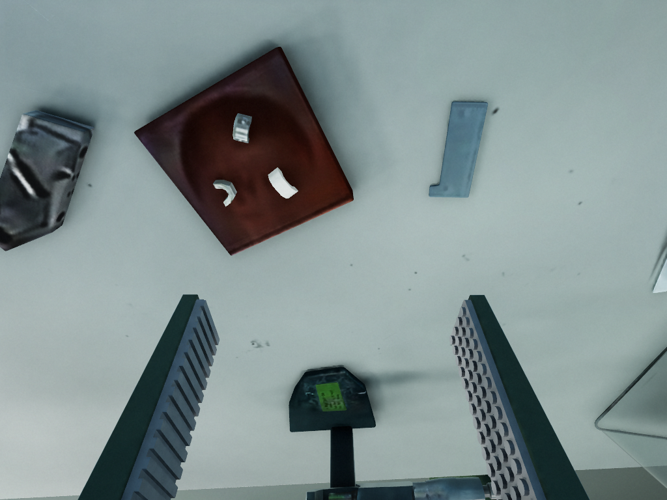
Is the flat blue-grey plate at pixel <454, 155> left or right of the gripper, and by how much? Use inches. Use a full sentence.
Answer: In the left-right direction, the flat blue-grey plate at pixel <454, 155> is displaced from the claw by 3.2 inches to the right.
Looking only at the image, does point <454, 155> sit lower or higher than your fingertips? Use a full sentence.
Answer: In the image, point <454, 155> appears higher than the fingertips.
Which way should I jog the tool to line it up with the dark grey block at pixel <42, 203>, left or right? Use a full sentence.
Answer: The lateral correction needed for the dark grey block at pixel <42, 203> is to the left.
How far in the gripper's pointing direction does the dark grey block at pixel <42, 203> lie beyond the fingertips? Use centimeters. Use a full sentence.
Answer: To be level with the dark grey block at pixel <42, 203>, the gripper must still advance 12.0 centimeters.
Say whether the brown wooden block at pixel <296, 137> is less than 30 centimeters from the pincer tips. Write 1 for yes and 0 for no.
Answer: 1
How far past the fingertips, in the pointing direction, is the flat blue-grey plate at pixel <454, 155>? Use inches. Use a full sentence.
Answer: In the gripper's forward direction, the gap from the tips to the flat blue-grey plate at pixel <454, 155> measures 5.4 inches.
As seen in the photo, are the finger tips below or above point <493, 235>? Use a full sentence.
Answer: In the photo, the finger tips are below point <493, 235>.
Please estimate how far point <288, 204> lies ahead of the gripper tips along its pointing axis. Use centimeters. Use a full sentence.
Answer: Projected onto the approach axis, the distance from the fingertips to point <288, 204> comes to 11.7 centimeters.
